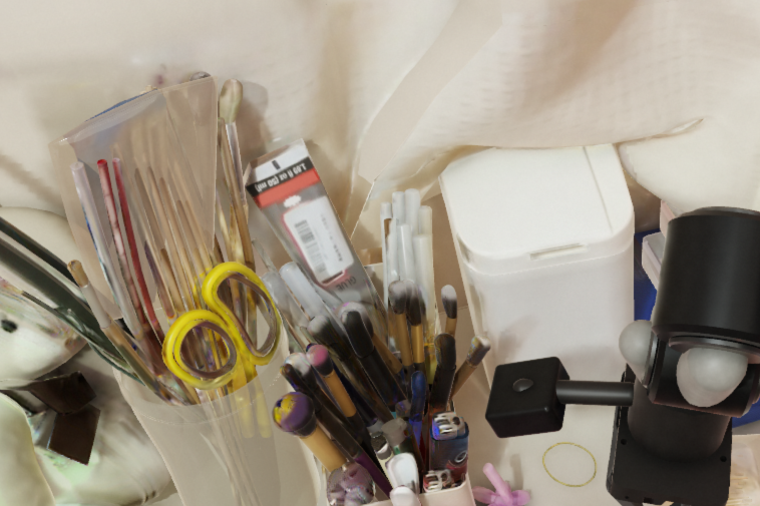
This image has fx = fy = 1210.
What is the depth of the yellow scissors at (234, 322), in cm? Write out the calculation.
Physical span ≈ 7.7 cm
Edge pixels: (190, 385), (263, 282)
Span in pixels = √((263 - 190)² + (385 - 282)²) = 126 px
Distance from the camera = focal length · physical span / span in pixels = 1210 · 7.7 / 126 = 73.9 cm
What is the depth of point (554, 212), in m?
0.81
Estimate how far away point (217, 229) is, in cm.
81.7
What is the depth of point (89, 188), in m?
0.65
